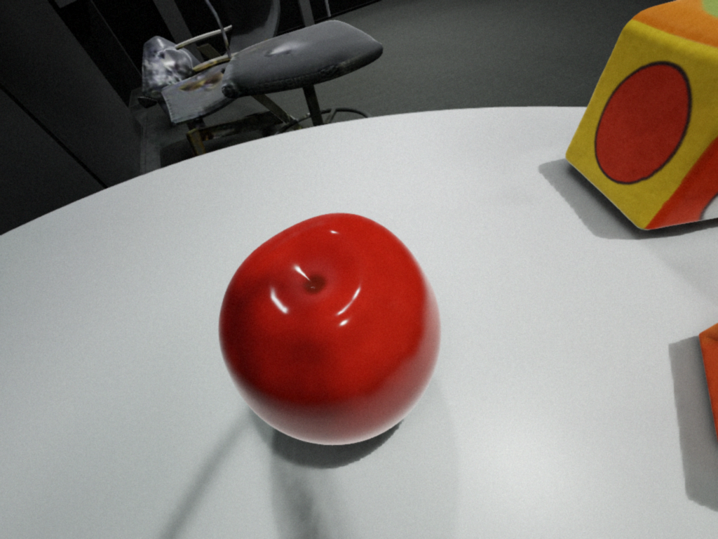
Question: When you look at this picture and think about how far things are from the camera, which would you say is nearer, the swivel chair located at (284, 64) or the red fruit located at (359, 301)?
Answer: the red fruit

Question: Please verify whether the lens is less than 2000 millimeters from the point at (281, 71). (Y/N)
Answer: Y

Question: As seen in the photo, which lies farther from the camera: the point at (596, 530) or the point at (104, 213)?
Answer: the point at (104, 213)

